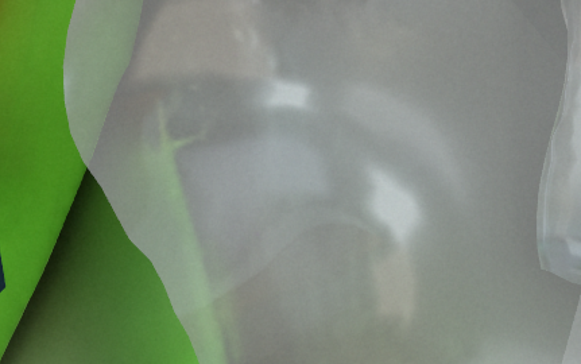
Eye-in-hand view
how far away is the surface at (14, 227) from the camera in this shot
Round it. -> 19 centimetres
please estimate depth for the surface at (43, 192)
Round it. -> 20 centimetres
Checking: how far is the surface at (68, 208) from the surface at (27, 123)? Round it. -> 3 centimetres
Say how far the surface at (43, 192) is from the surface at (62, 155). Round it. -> 1 centimetre
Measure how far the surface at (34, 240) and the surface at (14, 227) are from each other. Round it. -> 1 centimetre
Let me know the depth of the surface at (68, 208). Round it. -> 21 centimetres
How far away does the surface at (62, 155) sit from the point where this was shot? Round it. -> 20 centimetres
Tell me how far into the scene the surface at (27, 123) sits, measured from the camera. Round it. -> 19 centimetres
